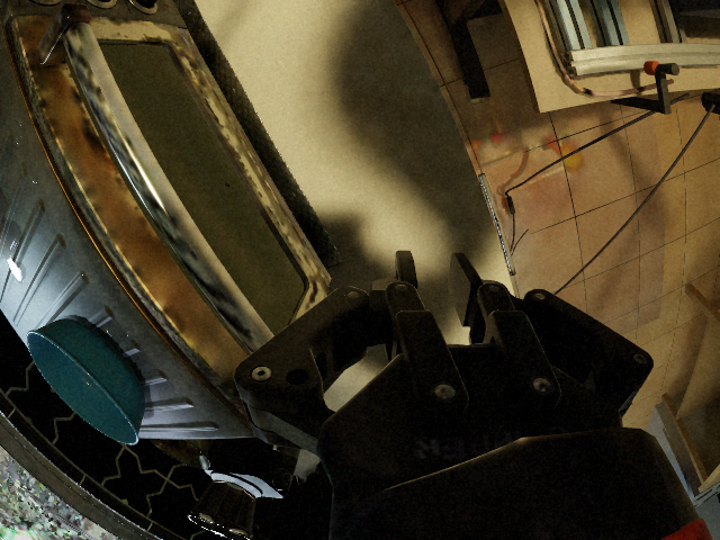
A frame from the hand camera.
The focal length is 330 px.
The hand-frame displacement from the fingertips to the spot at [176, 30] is 22.9 cm to the left, 18.9 cm up and 16.2 cm forward.
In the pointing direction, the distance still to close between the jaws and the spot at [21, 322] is 0.7 cm.
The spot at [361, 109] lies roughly 23.6 cm from the fingertips.
